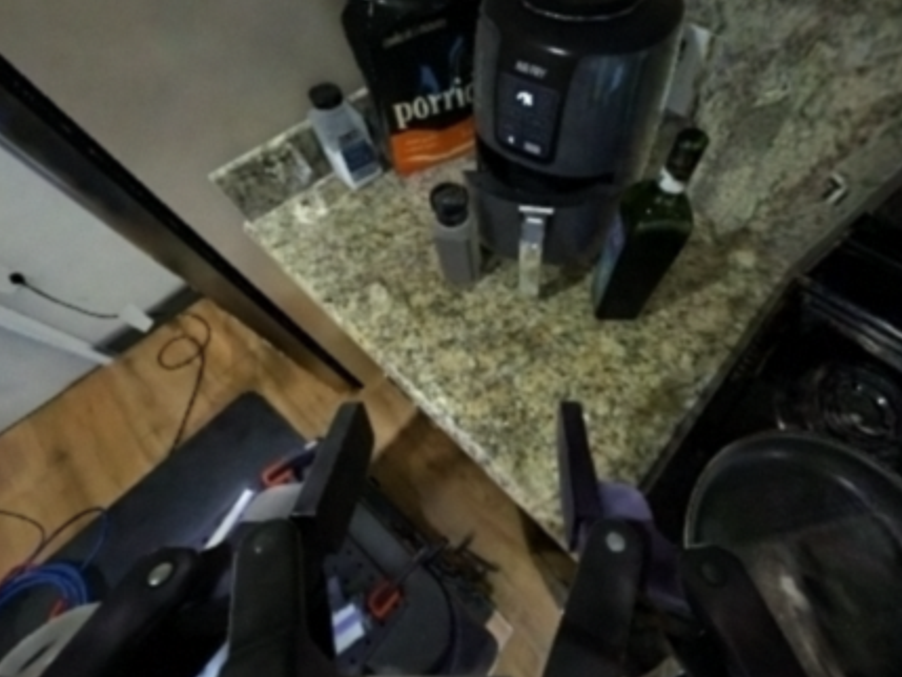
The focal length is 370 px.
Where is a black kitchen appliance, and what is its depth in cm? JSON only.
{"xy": [572, 26], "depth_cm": 41.9}
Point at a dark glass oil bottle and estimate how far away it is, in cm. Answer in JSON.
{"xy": [623, 286], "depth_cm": 51.7}
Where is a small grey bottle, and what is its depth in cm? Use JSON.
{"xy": [463, 244], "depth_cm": 55.2}
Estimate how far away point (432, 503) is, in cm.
132.3
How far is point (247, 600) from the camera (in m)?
0.073
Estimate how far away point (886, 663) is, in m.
0.361
